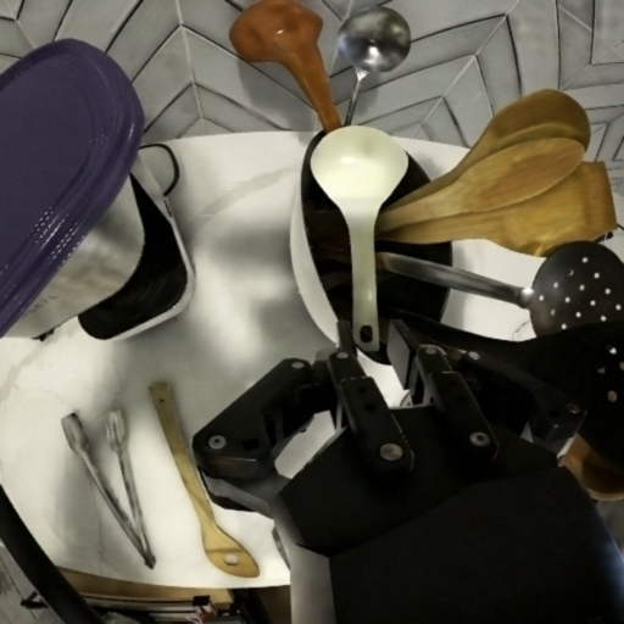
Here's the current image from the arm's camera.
Operator: So how much further back is point (513, 283) than the wooden spoon at (507, 176), then? Reply in plain English.
Robot: It's 24.8cm farther away.
Operator: Find the distance between the orange-brown ladle at (294, 32) and the camera. Reply in plain English.
Robot: 17.4cm from the camera.
Operator: how far is it point (174, 21) to the skimmer at (546, 322)
Reply in plain English.
Robot: Just about 38.3cm.
Operator: What's the distance between the orange-brown ladle at (294, 32) and the wooden turner at (564, 210)? Reply in plain English.
Robot: approx 22.9cm
